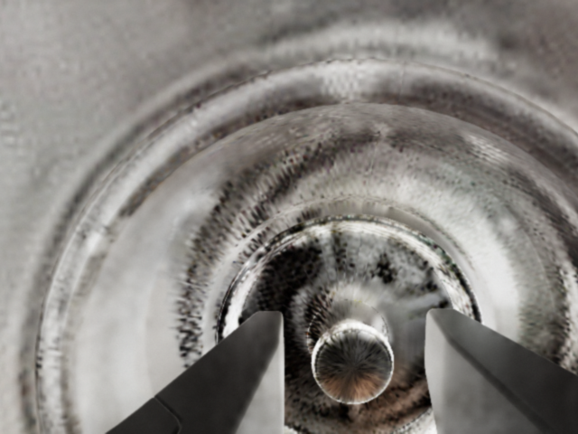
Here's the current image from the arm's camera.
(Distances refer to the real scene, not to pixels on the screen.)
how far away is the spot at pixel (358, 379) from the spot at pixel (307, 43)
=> 0.050 m.
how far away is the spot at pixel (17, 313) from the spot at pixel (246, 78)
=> 0.045 m.
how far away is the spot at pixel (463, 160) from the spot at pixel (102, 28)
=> 0.056 m.
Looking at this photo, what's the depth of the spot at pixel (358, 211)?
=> 0.119 m.
